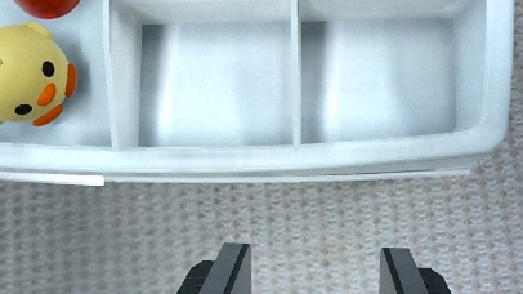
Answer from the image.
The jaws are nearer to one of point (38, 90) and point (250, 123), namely point (250, 123).
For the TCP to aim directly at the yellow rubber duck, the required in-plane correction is 94 millimeters to the left and 51 millimeters up.
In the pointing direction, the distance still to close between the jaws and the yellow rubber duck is 40 millimeters.
